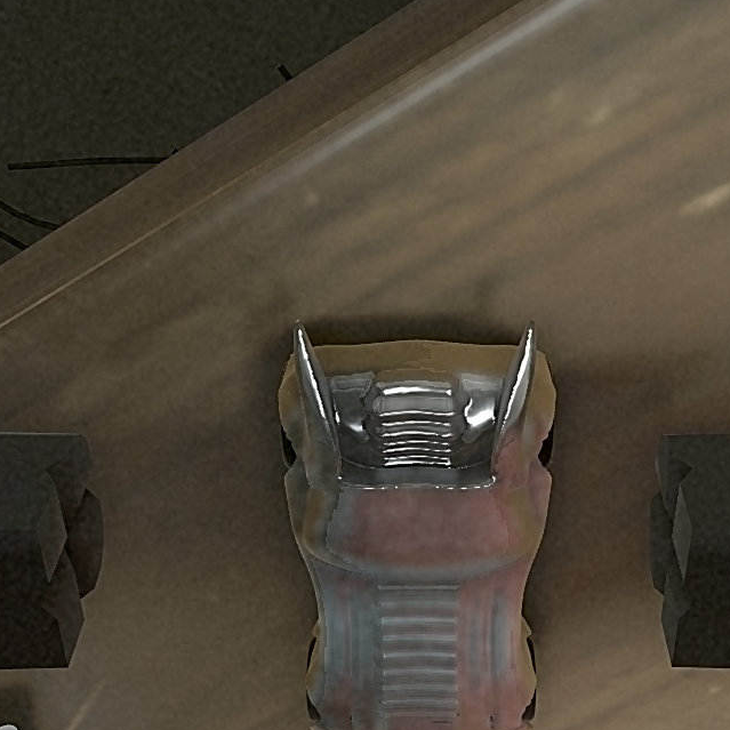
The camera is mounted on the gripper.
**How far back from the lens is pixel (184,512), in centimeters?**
It's roughly 15.9cm from the lens.

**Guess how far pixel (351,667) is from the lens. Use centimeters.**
Pixel (351,667) sits about 15.2cm away.

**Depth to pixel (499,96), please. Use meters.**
I'd say 0.126m.

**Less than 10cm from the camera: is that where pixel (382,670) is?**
No.

